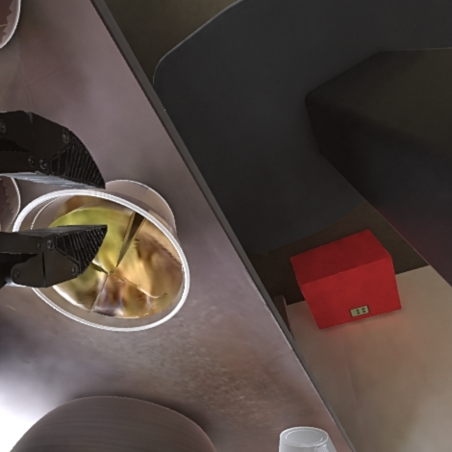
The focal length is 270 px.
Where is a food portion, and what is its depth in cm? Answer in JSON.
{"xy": [125, 301], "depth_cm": 24.5}
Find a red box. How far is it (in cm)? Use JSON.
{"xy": [333, 274], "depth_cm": 98.0}
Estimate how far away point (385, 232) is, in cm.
105.9
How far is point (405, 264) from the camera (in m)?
1.140
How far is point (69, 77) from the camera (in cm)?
21.7
